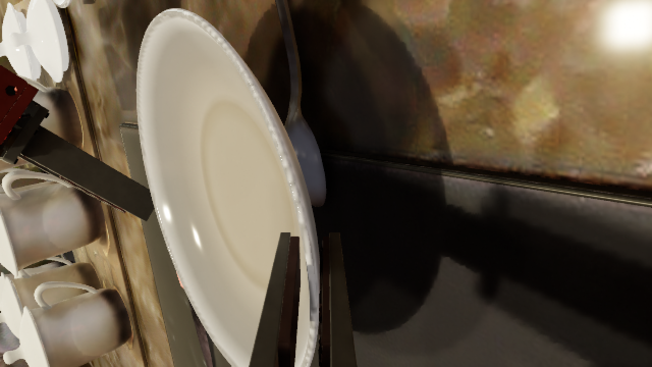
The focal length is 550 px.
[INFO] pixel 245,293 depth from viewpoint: 0.261 m
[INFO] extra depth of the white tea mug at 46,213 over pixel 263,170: 0.373 m
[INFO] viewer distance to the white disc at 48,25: 0.546 m
